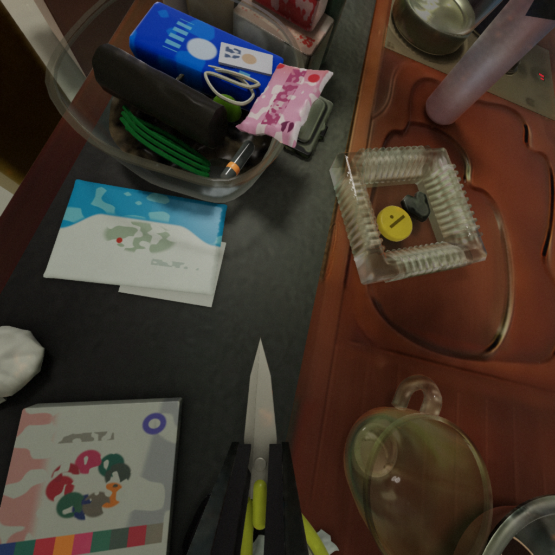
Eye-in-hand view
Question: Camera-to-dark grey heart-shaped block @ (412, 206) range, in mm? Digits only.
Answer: 312

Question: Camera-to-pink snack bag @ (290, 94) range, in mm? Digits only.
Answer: 223

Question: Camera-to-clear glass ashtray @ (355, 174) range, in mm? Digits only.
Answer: 287

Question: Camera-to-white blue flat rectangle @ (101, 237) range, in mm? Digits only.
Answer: 247

